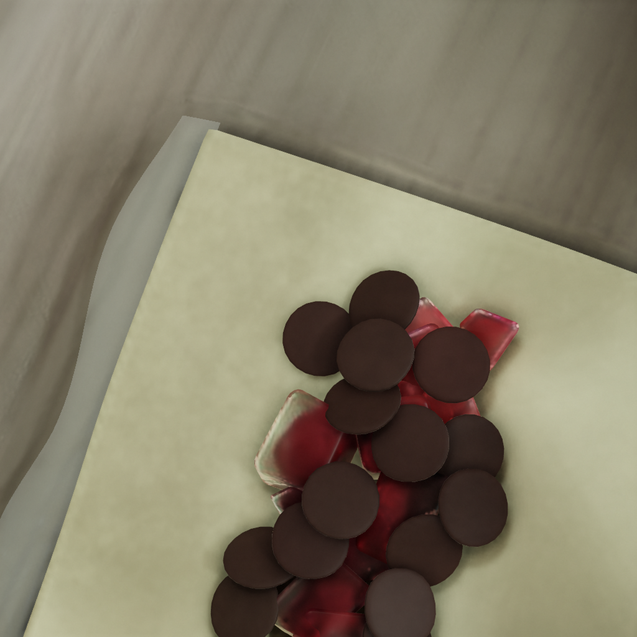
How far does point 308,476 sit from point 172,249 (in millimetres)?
80

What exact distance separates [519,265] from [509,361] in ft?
0.093

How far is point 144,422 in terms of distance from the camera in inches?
21.85

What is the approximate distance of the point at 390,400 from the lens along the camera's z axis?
53.9 cm

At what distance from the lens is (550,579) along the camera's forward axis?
1.800 feet

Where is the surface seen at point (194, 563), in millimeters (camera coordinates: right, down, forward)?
(-35, 70, 547)

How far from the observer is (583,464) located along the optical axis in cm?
55.5

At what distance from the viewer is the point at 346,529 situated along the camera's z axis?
534 mm

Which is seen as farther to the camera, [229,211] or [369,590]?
[229,211]

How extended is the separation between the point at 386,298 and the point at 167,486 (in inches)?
3.27

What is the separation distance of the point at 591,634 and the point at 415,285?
11.1 cm

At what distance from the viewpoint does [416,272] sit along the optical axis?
56.3 centimetres

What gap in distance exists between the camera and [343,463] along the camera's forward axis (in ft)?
1.773

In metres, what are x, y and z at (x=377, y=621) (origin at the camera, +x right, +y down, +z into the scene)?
(0.016, 0.084, 0.530)

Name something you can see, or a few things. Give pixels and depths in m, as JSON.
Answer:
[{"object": "brown chocolate chips", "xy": [422, 540], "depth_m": 0.536}, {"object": "chocolate chip", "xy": [442, 361], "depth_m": 0.545}]

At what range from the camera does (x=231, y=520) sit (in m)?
0.550
